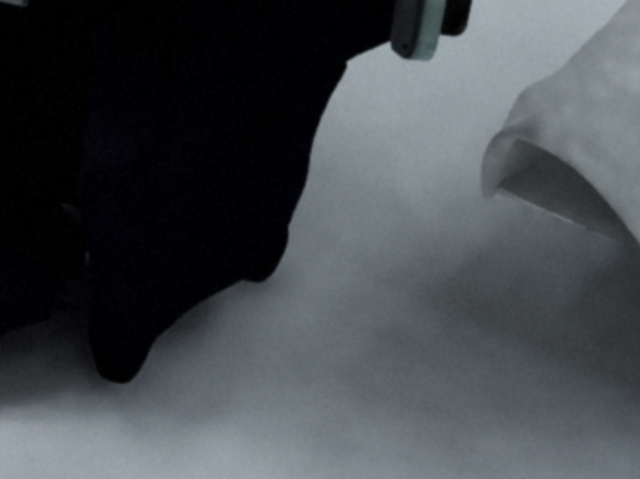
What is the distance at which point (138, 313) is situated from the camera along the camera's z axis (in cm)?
69.3

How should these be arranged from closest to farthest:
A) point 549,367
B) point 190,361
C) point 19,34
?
point 19,34 < point 190,361 < point 549,367

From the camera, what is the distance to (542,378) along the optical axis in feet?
2.504

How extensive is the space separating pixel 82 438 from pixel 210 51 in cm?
9.4

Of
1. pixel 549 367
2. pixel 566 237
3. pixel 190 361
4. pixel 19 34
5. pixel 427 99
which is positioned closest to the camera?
pixel 19 34

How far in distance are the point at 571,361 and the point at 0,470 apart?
7.26 inches

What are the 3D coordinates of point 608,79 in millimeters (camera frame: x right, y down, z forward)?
(76, -42, 776)

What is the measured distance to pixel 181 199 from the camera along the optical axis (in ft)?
2.236

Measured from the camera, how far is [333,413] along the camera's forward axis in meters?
0.717

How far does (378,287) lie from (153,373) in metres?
0.095

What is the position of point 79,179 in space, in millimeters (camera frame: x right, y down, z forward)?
(-53, -13, 653)

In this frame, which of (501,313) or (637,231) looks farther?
(501,313)

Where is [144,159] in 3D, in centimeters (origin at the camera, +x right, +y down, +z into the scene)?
(-3.9, -1.8, 65.4)

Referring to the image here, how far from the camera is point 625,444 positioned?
2.435ft

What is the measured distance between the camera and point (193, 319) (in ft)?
2.436

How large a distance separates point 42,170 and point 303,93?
0.073 meters

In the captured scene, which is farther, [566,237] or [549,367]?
[566,237]

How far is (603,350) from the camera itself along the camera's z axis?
78.7 centimetres

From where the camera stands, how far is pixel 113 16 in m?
0.674

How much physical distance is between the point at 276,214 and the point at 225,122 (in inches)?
2.25

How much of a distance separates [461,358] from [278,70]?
108 mm

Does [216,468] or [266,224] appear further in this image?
[266,224]

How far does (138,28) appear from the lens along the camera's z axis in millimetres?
673
